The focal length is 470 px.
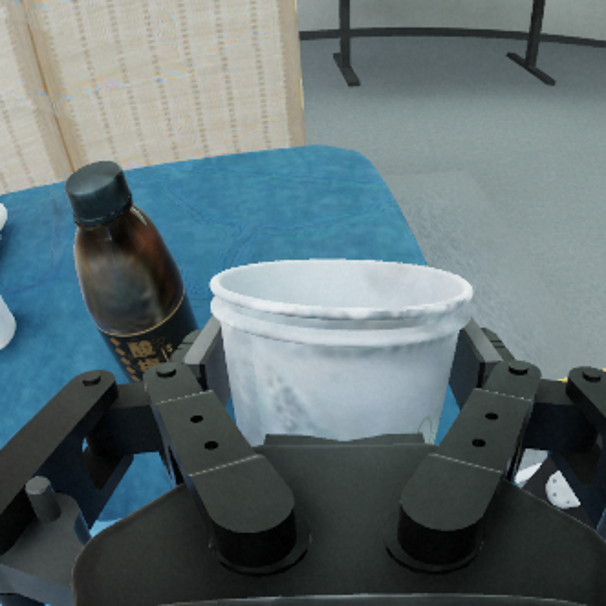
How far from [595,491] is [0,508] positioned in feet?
0.38

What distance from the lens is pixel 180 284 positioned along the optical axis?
254mm

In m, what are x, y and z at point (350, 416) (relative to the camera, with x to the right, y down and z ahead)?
(0.011, 0.027, 0.109)

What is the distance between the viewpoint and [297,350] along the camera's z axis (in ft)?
0.35

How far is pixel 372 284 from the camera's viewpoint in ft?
0.55

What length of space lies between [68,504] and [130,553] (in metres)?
0.03

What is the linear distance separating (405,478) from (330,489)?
1.3 cm

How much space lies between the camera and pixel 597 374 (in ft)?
0.32

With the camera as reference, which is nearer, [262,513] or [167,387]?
[262,513]

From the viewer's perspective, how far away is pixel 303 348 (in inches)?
4.14

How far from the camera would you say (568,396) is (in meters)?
0.10

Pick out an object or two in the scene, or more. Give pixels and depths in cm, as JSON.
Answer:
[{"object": "dark brown drink bottle", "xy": [125, 273], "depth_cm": 21.9}]

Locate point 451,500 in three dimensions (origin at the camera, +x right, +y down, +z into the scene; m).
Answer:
(0.020, 0.027, 0.058)

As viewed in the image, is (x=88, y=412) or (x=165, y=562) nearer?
(x=165, y=562)

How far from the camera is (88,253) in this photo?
21.2 centimetres

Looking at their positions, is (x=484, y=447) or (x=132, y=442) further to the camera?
(x=132, y=442)

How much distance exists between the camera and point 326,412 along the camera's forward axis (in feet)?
0.36
